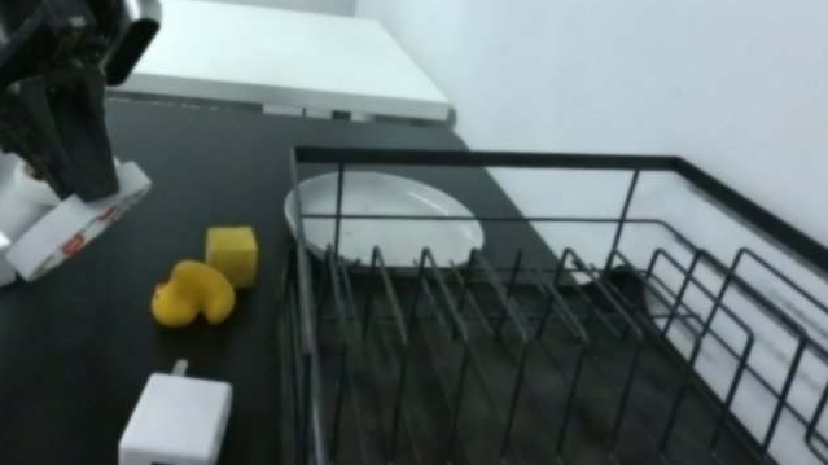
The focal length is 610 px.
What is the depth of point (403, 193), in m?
0.65
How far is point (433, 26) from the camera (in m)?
1.14
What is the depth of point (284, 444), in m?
0.32
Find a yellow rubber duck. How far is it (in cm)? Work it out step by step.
Location: (204, 295)
Edge pixels: (154, 296), (233, 288)
Span in the image = √((233 − 154)² + (296 − 288)²) = 79 px
True span ≈ 5.2 cm
Distance = focal length × true span ÷ span in the image = 610 × 5.2 ÷ 79 = 40.2 cm
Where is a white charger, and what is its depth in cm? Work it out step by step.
Location: (189, 431)
Edge pixels: (133, 412), (222, 436)
Span in the image = √((222 − 133)² + (436 − 412)²) = 92 px
True span ≈ 4.8 cm
Distance = focal length × true span ÷ span in the image = 610 × 4.8 ÷ 92 = 31.8 cm
